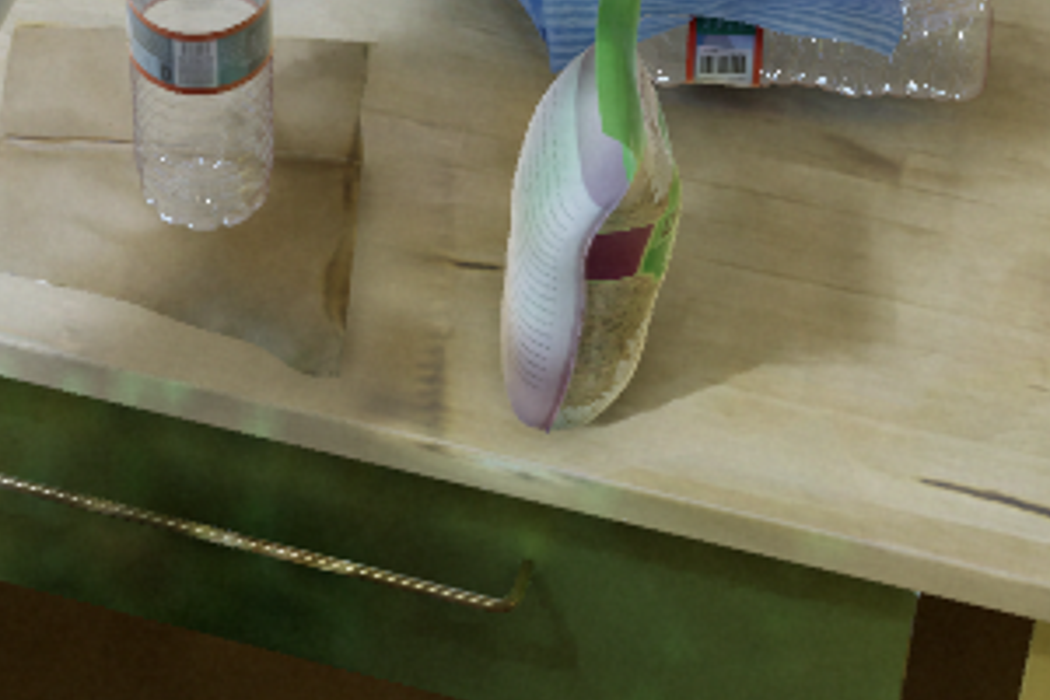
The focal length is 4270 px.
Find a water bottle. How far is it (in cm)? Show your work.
Position in the image: (211, 183)
Edges: (130, 63), (272, 63)
Span in pixels = 272 - 130 = 142 px
Physical span ≈ 6.3 cm
Depth = focal length · physical span / span in pixels = 4270 · 6.3 / 142 = 189.4 cm
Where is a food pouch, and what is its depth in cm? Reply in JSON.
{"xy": [561, 358], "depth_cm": 183.9}
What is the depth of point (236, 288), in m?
1.936
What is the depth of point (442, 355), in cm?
190.8
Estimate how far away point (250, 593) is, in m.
2.043
